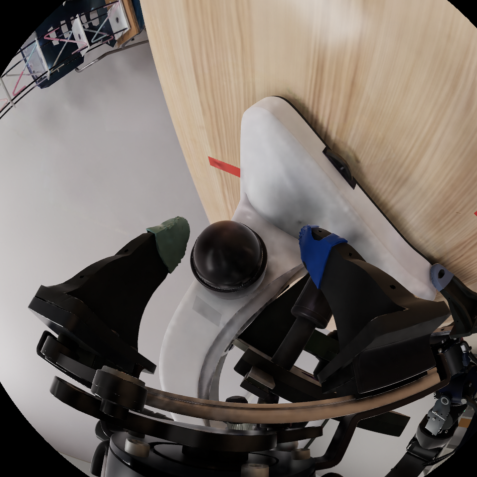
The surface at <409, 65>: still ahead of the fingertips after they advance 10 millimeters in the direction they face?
yes
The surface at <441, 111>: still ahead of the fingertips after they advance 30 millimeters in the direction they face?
no
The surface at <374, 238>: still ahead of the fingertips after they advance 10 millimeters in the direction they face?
yes
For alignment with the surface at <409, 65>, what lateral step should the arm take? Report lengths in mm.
107 to the right
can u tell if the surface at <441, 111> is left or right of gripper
right
